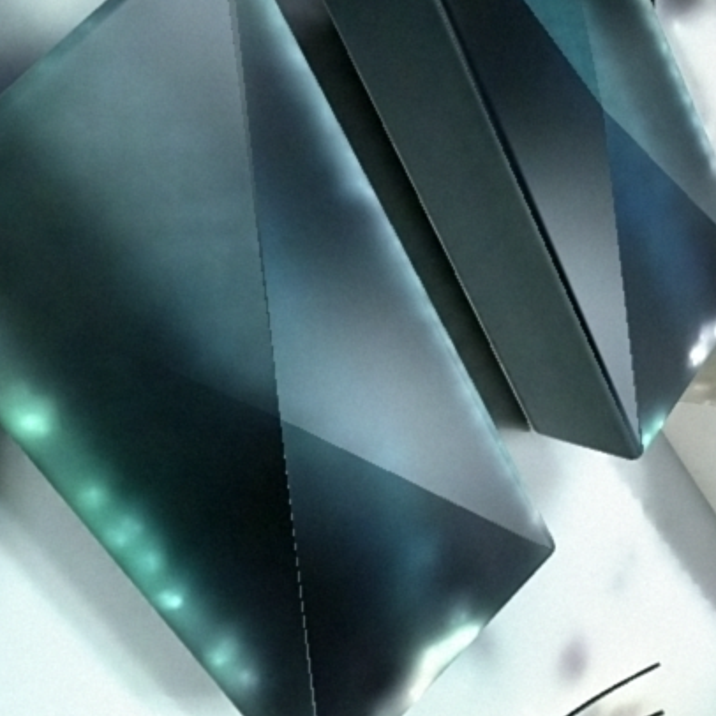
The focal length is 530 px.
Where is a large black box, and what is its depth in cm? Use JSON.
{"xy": [581, 281], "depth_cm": 19.5}
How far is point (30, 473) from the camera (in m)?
0.177
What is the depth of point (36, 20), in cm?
17.3
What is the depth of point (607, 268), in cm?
19.9
